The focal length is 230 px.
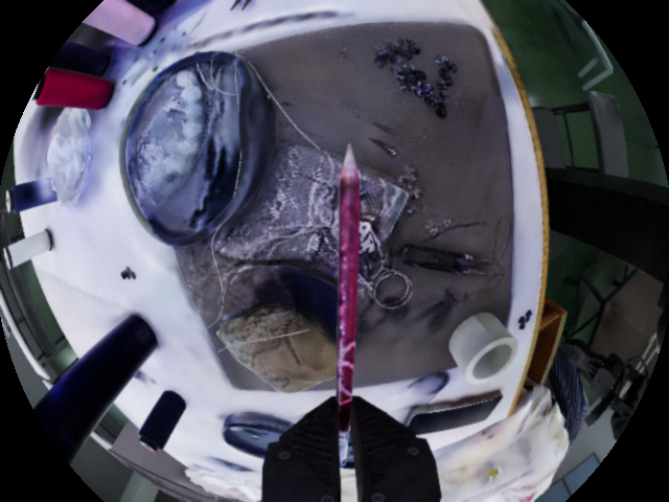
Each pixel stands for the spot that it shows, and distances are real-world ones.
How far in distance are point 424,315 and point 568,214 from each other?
55.8 centimetres

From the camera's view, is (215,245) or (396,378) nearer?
(215,245)

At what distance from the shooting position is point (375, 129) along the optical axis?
15.8 centimetres

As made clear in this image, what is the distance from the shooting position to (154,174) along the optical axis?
0.512 ft

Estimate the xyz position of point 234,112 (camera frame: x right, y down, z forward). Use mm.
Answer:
(-79, -109, 151)

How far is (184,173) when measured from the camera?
0.527ft

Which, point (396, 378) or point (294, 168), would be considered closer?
point (294, 168)

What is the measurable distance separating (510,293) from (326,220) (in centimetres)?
21.0

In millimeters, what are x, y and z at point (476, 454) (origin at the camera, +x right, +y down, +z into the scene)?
(293, 421, 291)

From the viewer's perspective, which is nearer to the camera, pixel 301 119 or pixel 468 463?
pixel 301 119

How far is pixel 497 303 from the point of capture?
8.07 inches

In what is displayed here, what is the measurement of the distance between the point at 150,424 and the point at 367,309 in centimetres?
35.8

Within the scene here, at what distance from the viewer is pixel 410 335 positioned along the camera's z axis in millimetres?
216

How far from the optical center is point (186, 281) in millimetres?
202

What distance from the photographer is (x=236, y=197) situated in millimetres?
149

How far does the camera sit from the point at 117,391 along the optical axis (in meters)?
0.14

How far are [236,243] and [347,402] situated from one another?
5.60 inches
